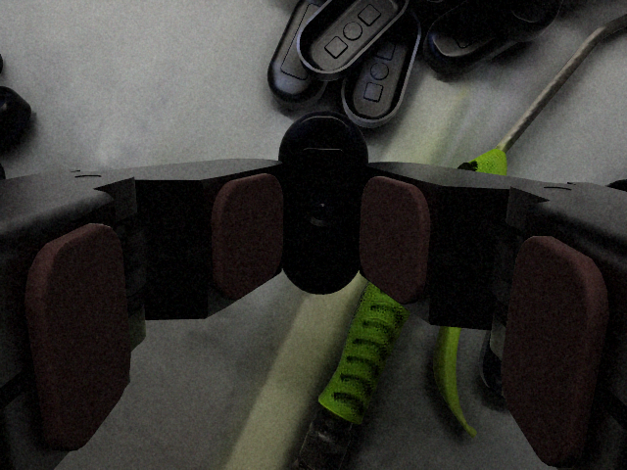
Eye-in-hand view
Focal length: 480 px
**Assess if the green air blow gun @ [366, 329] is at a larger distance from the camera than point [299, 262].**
yep

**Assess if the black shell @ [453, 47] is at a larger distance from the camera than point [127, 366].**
yep

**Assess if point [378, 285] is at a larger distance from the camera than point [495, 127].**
nope

